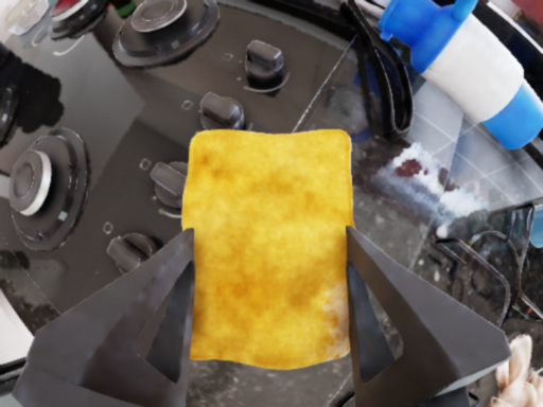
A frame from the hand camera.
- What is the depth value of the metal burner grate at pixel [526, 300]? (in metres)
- Around 0.173 metres.
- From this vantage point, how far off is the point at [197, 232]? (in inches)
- Around 3.9 inches.
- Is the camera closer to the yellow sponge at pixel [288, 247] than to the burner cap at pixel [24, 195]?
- Yes.
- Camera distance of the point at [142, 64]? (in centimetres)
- Around 24.0 centimetres.
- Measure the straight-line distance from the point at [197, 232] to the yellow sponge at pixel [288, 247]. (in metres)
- Around 0.036 metres.
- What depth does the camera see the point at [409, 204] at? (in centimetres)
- Around 21.8 centimetres.
